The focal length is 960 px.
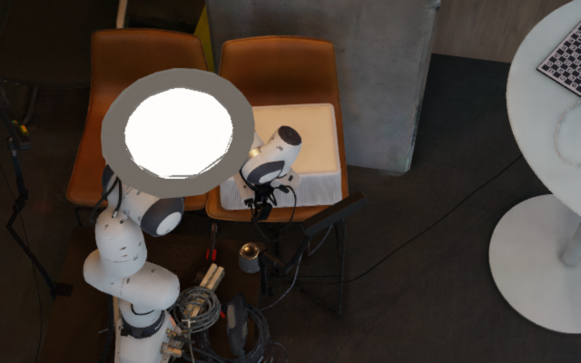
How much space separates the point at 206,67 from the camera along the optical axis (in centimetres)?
311.4

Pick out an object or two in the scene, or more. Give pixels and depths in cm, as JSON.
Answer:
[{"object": "steel cup", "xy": [252, 266], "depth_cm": 285.5}]

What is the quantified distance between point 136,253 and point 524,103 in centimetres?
125.0

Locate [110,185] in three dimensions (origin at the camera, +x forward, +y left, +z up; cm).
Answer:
(219.4, 41.3, -0.9)

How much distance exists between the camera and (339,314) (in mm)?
3581

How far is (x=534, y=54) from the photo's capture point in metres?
2.903

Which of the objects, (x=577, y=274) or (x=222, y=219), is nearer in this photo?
(x=222, y=219)

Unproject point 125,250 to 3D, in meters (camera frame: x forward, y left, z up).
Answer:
(2.223, 0.382, -0.161)

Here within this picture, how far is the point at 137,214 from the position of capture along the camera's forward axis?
215.4 cm

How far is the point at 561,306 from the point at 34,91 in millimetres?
2337

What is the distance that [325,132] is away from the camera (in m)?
2.960

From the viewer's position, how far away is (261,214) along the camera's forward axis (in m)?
2.656

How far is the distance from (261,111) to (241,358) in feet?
2.568

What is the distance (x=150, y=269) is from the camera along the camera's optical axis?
7.891ft

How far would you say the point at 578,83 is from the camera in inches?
111.77

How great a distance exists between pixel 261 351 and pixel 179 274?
350mm

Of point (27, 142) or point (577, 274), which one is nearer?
point (27, 142)

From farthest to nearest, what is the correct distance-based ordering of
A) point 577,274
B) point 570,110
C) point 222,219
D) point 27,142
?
1. point 577,274
2. point 222,219
3. point 570,110
4. point 27,142
